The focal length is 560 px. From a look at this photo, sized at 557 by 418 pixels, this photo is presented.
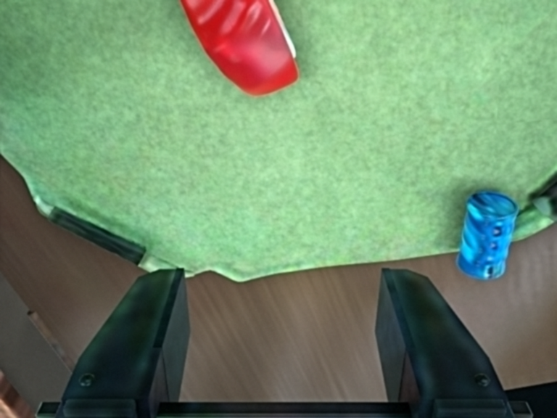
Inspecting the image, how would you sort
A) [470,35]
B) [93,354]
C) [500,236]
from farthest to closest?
[500,236]
[470,35]
[93,354]

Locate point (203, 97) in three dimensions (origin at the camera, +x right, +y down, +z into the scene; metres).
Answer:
(-0.033, -0.049, 0.249)

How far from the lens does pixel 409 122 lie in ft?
0.82

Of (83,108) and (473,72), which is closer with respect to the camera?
(473,72)

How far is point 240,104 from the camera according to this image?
250mm

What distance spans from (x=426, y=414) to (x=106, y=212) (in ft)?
0.72

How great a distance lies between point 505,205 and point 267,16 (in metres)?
0.14

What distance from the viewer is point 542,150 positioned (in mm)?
252

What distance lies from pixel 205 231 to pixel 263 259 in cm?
3.4

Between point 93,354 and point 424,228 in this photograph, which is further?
point 424,228

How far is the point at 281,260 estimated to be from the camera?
0.971 feet

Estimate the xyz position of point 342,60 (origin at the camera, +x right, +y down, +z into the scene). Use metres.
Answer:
(0.027, -0.062, 0.236)

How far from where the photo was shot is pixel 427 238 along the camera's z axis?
0.28 metres

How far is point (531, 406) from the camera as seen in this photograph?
479mm

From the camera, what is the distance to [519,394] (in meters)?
0.49

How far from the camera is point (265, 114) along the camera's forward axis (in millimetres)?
252

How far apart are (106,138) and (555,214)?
21.2 cm
